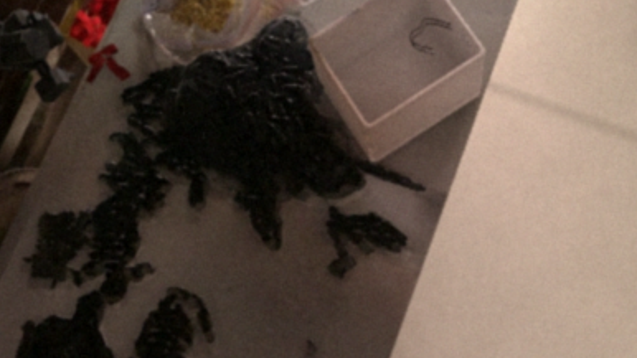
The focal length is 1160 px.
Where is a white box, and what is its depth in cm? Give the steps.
Location: (385, 60)
Edge pixels: (334, 105), (463, 21)
Size in the image = √((463 - 334)² + (105 - 21)²) = 154 px
Actual size ≈ 31.2 cm
Distance from the camera = focal length × actual size / size in the image = 1160 × 31.2 / 154 = 235.0 cm
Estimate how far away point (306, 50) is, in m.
2.40
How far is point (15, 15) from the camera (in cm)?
220.1
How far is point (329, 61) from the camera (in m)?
2.35
